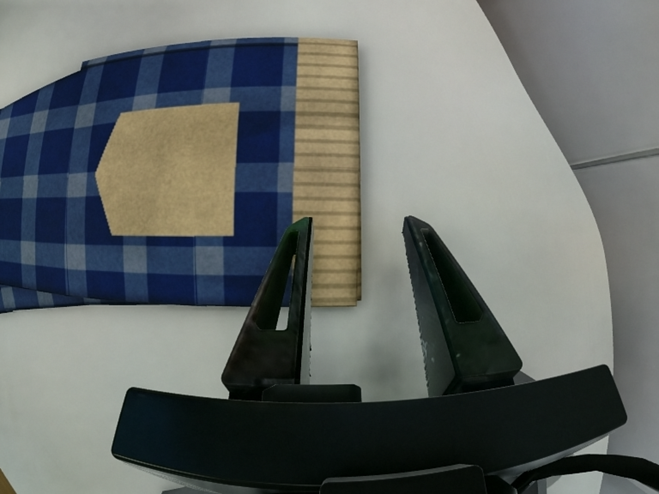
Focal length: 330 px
Please estimate how far point x=603, y=303 lies from point x=377, y=88.
(a) 23.1 cm
(b) 34.5 cm
(c) 51.7 cm
(d) 15.4 cm
a
Depth estimate for point x=468, y=87, please.
(a) 9.0 cm
(b) 4.7 cm
(c) 17.0 cm
(d) 32.3 cm
c
Work out whether point x=603, y=303 or point x=641, y=125 is the more distant one.
(a) point x=603, y=303
(b) point x=641, y=125
a
What's the camera's distance to point x=534, y=14?
(a) 18.3 cm
(b) 25.9 cm
(c) 12.9 cm
a
Length of the straight line joining point x=534, y=14 and point x=62, y=342?
(a) 28.3 cm
(b) 41.8 cm
b
how far is it point x=24, y=84 to point x=641, y=125
(a) 42.1 cm
(b) 72.0 cm
a
distance from camera to point x=377, y=88?
(a) 77.3 cm
(b) 16.5 cm
(c) 35.7 cm
b
Report the depth value at point x=24, y=84.
(a) 7.7 cm
(b) 24.7 cm
(c) 13.8 cm
(d) 44.4 cm
c
